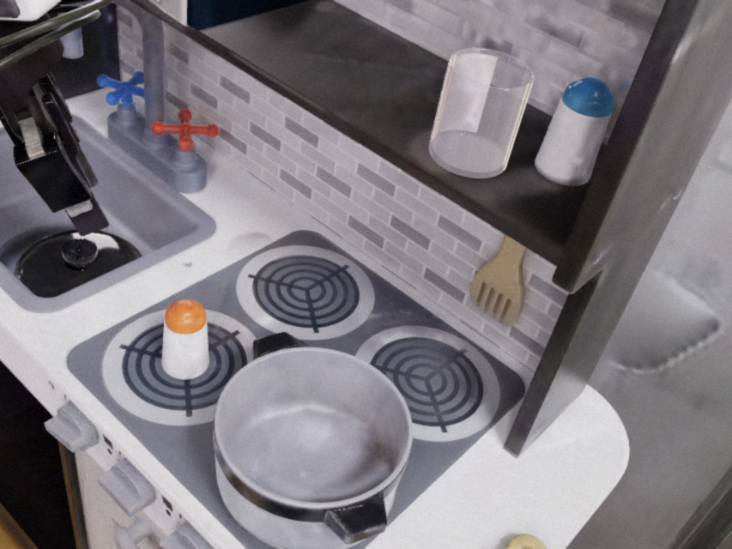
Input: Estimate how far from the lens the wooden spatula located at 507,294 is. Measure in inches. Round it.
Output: approx. 24 inches
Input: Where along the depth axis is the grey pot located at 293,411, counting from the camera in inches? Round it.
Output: approx. 22 inches
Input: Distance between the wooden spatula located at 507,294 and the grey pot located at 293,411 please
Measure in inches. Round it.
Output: approx. 7 inches
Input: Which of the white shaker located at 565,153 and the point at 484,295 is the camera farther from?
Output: the point at 484,295
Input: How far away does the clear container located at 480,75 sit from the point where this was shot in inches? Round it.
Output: approx. 18 inches
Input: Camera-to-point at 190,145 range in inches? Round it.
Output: approx. 28 inches
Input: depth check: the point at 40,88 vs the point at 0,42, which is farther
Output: the point at 40,88
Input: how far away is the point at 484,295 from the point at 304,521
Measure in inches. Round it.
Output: approx. 10 inches
